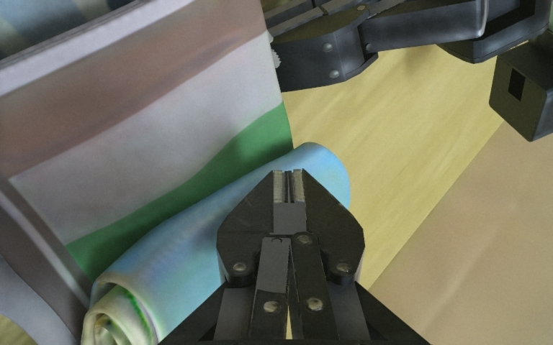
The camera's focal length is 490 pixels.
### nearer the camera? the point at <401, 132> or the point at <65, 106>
the point at <65, 106>

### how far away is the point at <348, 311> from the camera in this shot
129 millimetres

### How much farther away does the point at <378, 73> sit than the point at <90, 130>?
190 millimetres

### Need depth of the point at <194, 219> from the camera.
182 millimetres

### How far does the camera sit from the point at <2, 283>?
162 millimetres

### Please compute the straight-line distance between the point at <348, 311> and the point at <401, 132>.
296 millimetres

